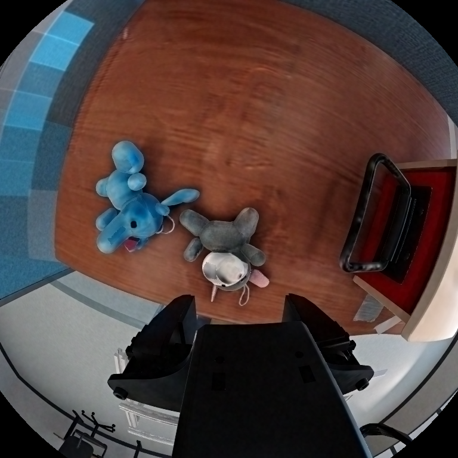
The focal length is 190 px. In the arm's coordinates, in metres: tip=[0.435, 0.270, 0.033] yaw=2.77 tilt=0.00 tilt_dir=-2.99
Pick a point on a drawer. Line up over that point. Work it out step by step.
Drawer: pixel (392, 238)
Going straight down, the gripper lands at: (237, 285)
Offset right in the picture ≈ 0.131 m
Offset up in the picture ≈ 0.037 m
Picture right, in the arm's axes = (cos(yaw), sin(yaw)) = (cos(2.77), sin(2.77)) = (-0.932, 0.363)
Picture up, in the arm's axes = (-sin(yaw), cos(yaw)) = (-0.363, -0.932)
Move = offset right × picture right + offset up × picture up = 0.131 × (-0.932, 0.363) + 0.037 × (-0.363, -0.932) = (-0.136, 0.013) m
New position = tip + move = (0.435, 0.270) + (-0.136, 0.013) = (0.299, 0.283) m
Length of the move = √((-0.136)² + 0.013²) = 0.137 m
Lined up already (within 0.02 m)? 0.137 ≥ 0.02, so no
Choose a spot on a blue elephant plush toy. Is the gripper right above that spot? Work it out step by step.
Blue elephant plush toy: pixel (134, 216)
Going straight down, the gripper lands at: (237, 285)
Offset right in the picture ≈ -0.073 m
Offset up in the picture ≈ 0.053 m
Picture right, in the arm's axes = (cos(yaw), sin(yaw)) = (cos(2.77), sin(2.77)) = (-0.932, 0.363)
Picture up, in the arm's axes = (-sin(yaw), cos(yaw)) = (-0.363, -0.932)
Move = offset right × picture right + offset up × picture up = -0.073 × (-0.932, 0.363) + 0.053 × (-0.363, -0.932) = (0.049, -0.076) m
New position = tip + move = (0.435, 0.270) + (0.049, -0.076) = (0.484, 0.194) m
Length of the move = √(0.049² + (-0.076)²) = 0.090 m
Lined up (within 0.02 m)? 0.090 ≥ 0.02, so no
